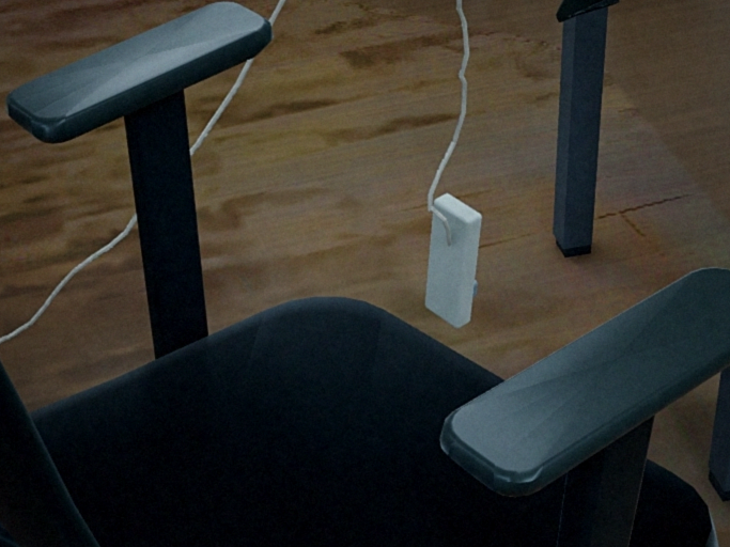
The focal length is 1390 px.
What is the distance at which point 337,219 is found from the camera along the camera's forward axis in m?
2.515

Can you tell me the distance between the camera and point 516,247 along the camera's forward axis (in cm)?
241.9

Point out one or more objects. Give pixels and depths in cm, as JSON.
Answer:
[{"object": "white power cable", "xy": [465, 87], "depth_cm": 187.1}, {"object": "white power strip", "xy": [456, 264], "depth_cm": 198.9}]

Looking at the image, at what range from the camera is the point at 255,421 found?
1.249 metres

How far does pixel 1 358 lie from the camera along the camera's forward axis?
2.211 m

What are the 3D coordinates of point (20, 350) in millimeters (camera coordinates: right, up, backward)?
(-549, -124, -2225)

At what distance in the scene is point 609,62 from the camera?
9.831ft

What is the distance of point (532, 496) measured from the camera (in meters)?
1.151

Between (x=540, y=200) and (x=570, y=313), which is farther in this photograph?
(x=540, y=200)

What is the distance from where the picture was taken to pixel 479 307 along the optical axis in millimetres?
2277

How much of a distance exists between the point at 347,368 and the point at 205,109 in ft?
5.434

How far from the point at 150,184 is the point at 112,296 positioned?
3.626 feet

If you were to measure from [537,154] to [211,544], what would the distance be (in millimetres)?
1692

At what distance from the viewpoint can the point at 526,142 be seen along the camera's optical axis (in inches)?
107.15

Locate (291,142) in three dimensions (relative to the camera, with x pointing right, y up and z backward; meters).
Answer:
(-0.146, 0.259, -2.756)

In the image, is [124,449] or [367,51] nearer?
[124,449]

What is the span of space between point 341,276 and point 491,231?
292 millimetres

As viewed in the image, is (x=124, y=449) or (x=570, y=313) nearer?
(x=124, y=449)
